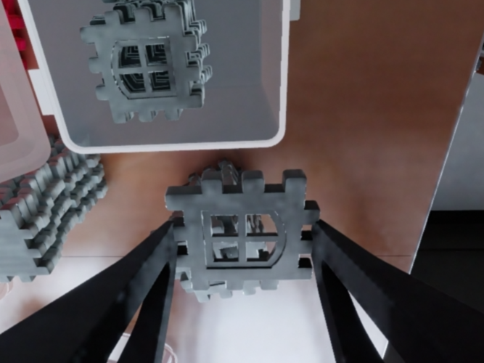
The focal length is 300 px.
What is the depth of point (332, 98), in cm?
21.1
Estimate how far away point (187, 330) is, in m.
0.333
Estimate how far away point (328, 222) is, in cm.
25.9
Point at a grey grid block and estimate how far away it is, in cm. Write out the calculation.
Location: (249, 202)
Edge pixels: (173, 232), (301, 229)
Apparent size = √((301 - 173)² + (232 - 229)²) = 128 px
Physical size ≈ 4.6 cm
Depth = focal length × physical size / apparent size = 300 × 4.6 / 128 = 10.8 cm
